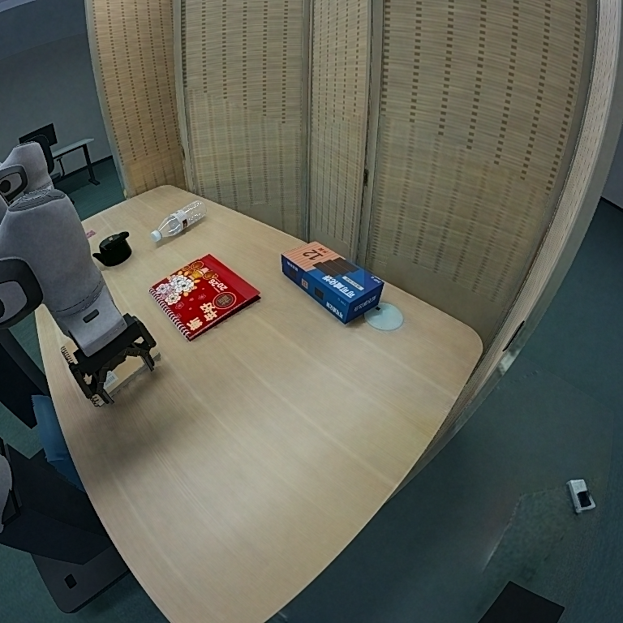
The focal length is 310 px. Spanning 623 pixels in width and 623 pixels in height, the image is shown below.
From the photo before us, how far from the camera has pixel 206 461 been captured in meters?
0.369

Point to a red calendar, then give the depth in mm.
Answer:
(208, 299), 590 mm

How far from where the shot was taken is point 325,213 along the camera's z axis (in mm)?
1086

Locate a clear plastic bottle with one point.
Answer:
[165, 230]

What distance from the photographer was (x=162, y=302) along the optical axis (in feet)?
1.943

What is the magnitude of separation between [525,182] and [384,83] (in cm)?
40.8

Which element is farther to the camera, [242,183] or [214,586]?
[242,183]

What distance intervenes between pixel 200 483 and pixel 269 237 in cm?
62.9

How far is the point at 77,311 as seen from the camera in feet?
0.936

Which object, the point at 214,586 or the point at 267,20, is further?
the point at 267,20

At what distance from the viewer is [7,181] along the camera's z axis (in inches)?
16.50

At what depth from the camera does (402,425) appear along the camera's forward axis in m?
0.413

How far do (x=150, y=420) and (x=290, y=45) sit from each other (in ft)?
3.934

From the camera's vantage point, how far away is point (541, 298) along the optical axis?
10.40 inches

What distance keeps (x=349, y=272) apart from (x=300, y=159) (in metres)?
0.761

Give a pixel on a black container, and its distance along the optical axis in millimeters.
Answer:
(118,255), 707 millimeters

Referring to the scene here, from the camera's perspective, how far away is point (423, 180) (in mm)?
684

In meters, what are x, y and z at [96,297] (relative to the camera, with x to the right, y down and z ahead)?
(-0.258, -0.017, 0.305)

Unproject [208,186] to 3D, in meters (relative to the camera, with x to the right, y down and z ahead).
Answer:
(-0.411, -0.499, 1.108)

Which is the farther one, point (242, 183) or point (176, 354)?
point (242, 183)
